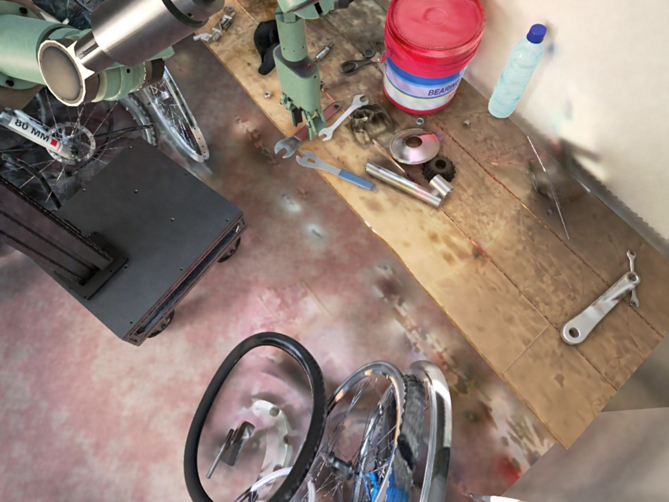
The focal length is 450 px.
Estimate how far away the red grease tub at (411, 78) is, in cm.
96.0
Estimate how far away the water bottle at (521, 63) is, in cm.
94.8
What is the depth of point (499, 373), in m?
0.836
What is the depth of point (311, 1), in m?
0.418
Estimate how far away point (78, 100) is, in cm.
62.1
